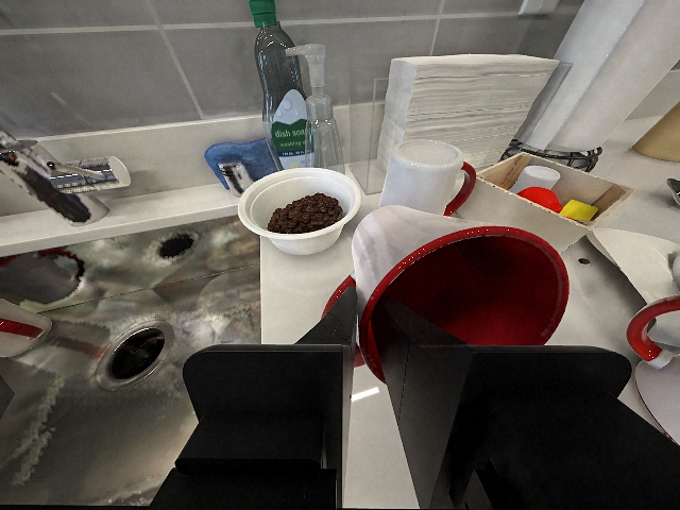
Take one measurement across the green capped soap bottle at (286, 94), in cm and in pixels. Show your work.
True size ≈ 6.0 cm
Opposite edges: (263, 97), (304, 92)
Size in pixels = sqrt((304 - 263)^2 + (97 - 92)^2) = 41 px
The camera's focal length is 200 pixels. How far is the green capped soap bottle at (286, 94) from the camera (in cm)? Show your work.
Depth = focal length * true size / size in pixels = 200 * 6.0 / 41 = 29.3 cm
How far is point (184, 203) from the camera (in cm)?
35.0
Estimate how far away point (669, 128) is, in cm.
38.4
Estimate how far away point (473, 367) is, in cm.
3.4
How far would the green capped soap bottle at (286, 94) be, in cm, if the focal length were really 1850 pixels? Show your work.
Depth = focal length * true size / size in pixels = 1850 * 6.0 / 41 = 270.7 cm
